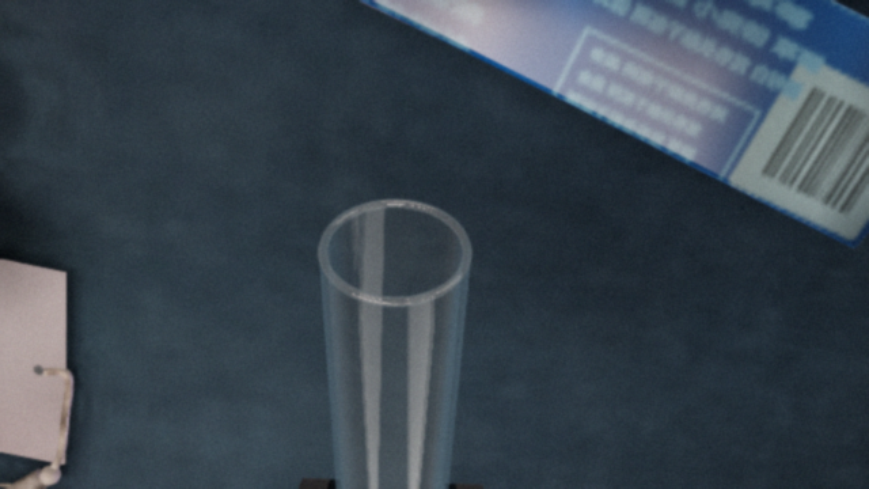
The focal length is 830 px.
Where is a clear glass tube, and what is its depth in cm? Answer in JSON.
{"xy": [387, 298], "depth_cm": 10.2}
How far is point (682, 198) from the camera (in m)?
0.246
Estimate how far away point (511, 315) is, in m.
0.259
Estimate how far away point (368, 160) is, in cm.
24.3
